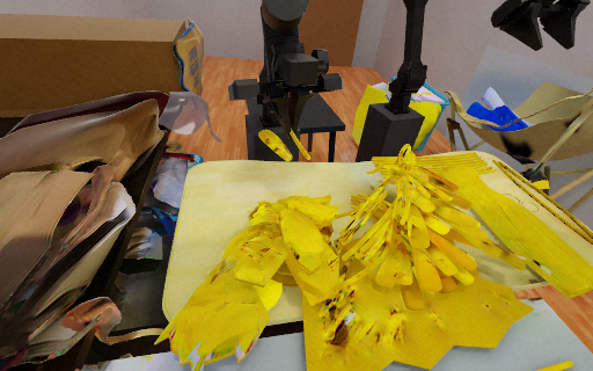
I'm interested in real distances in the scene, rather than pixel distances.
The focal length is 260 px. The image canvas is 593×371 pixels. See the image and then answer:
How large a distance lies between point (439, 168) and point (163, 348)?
76.5 cm

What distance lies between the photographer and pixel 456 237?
15.68 inches

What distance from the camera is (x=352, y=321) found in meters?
0.342

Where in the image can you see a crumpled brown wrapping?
[52,259]

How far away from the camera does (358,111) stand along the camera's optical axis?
164.9 cm

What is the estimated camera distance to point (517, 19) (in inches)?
18.95

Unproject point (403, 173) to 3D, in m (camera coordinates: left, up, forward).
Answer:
(-0.163, 0.019, 0.392)

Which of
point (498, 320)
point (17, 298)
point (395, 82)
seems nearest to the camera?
point (17, 298)

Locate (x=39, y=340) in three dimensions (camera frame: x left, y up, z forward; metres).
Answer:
(0.267, -0.161, 0.269)

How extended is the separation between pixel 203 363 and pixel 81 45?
691 mm

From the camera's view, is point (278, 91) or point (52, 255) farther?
point (278, 91)

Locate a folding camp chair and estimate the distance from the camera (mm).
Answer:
[539,140], 801 mm

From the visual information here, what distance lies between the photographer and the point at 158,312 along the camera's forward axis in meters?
0.509

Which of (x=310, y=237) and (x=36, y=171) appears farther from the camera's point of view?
(x=36, y=171)

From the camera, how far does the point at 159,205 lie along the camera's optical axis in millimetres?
719

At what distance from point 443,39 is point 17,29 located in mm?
2213

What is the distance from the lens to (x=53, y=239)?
1.096ft

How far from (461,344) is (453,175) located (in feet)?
1.184

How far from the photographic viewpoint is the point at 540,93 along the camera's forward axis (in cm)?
108.6
